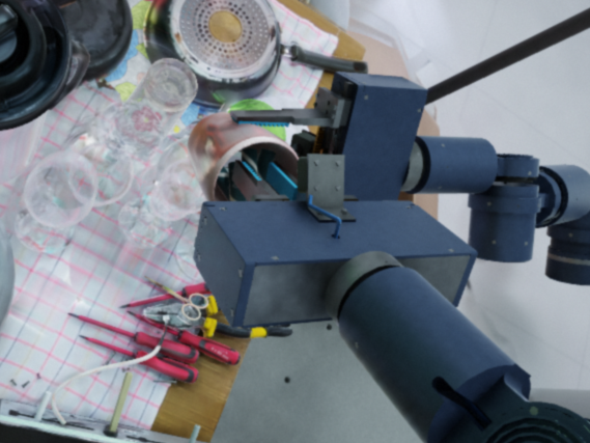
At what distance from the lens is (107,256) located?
0.797m

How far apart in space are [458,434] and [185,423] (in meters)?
0.567

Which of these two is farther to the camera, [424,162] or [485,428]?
[424,162]

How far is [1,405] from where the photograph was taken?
0.686m

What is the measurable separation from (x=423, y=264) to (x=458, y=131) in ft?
6.025

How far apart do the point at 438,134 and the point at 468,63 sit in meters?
0.771

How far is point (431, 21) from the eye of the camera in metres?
2.199

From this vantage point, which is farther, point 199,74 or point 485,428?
point 199,74

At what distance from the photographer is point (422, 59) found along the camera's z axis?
7.026 feet

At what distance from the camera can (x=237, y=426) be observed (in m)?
1.180

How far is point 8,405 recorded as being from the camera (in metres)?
0.692

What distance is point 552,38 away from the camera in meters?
1.173

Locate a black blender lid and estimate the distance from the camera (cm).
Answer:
[7, 77], 52.8 cm

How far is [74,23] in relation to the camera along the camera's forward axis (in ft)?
2.652

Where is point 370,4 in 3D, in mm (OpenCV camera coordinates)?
(243, -699, 2091)

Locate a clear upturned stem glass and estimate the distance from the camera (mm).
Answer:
[120, 139], 627 mm

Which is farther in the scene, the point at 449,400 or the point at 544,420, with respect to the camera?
the point at 449,400

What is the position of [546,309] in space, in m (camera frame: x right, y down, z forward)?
(0.813, 0.285, 2.152)

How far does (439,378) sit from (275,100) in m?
0.709
